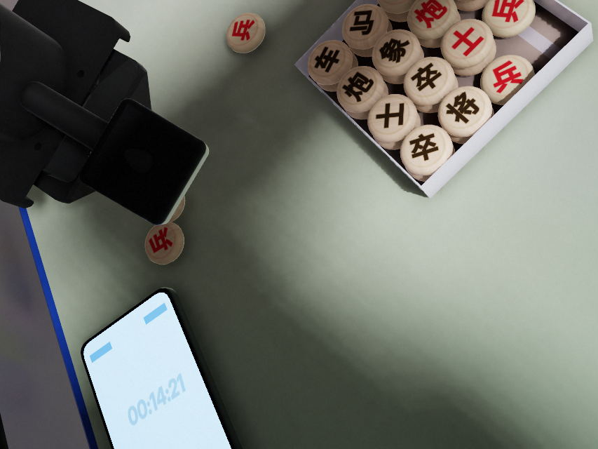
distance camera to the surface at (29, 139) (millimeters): 332
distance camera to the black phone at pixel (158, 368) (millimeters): 396
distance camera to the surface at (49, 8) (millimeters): 346
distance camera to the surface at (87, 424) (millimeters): 419
